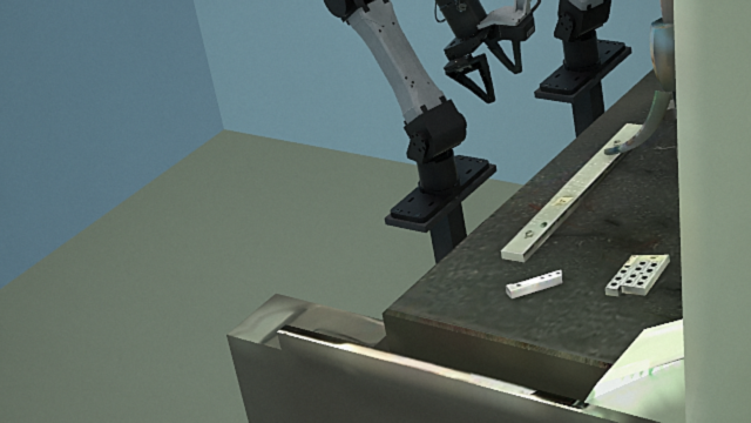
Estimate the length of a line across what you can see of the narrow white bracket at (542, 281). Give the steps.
True size ≈ 8.6 cm
Endpoints: (506, 292), (563, 276)
Size in the image = sqrt((563 - 506)^2 + (292 - 276)^2) = 59 px
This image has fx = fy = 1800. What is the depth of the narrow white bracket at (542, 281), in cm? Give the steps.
Distance = focal length * true size / size in the image = 1800 * 8.6 / 59 = 262.4 cm
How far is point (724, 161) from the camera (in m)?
1.99
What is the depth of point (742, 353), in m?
2.12
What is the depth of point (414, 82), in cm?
283.6
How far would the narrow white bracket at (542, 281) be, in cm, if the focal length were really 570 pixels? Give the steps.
Distance = focal length * true size / size in the image = 570 * 8.6 / 59 = 83.1 cm
